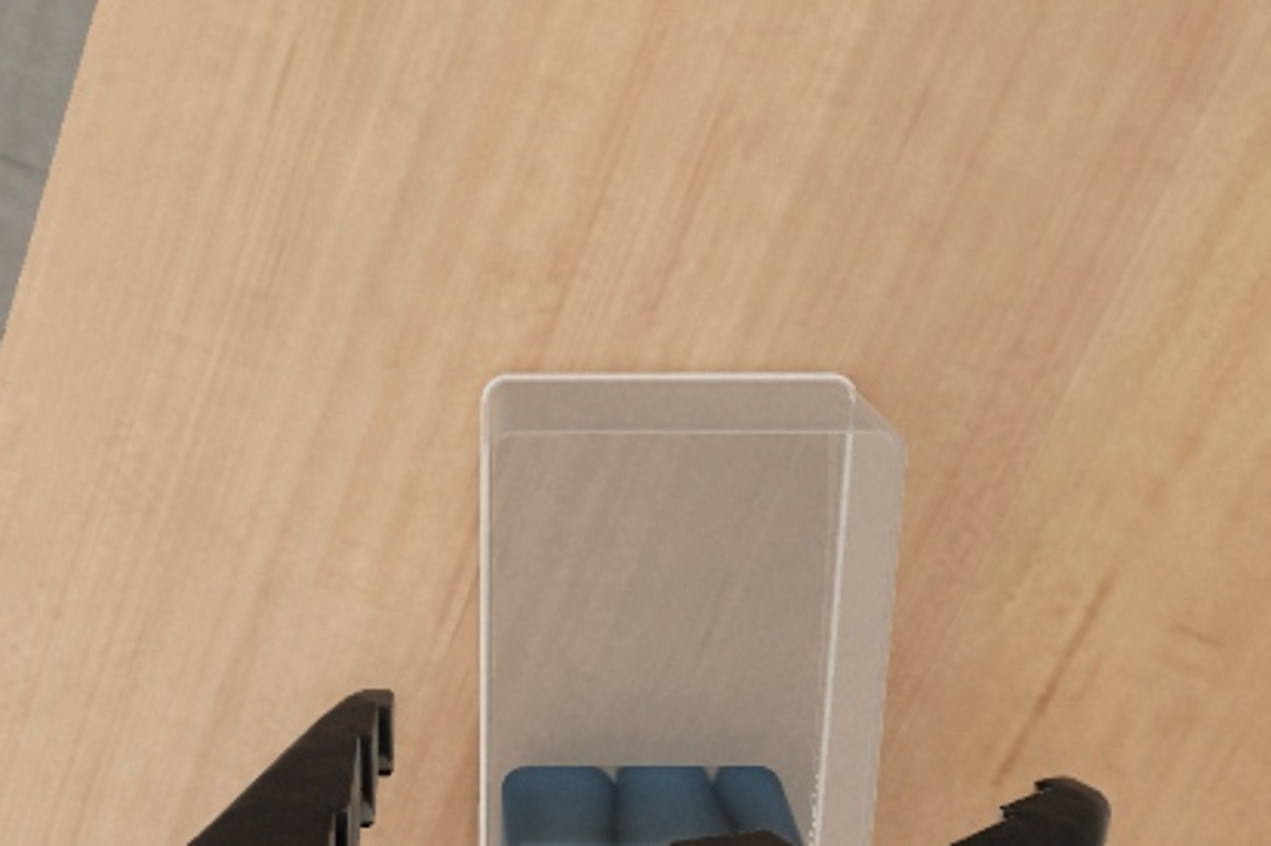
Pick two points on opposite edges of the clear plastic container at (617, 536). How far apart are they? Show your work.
Physical size ~ 6.1 cm
Edge pixels: (480, 633), (888, 633)
Apparent size = 888 - 480 = 408 px
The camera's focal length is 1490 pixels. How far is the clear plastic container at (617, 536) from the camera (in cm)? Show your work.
Distance = focal length * physical size / apparent size = 1490 * 6.1 / 408 = 22.3 cm
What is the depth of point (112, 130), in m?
0.210
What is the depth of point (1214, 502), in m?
0.228
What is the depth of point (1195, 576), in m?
0.231
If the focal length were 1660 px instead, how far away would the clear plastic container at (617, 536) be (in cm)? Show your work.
Distance = focal length * physical size / apparent size = 1660 * 6.1 / 408 = 24.8 cm
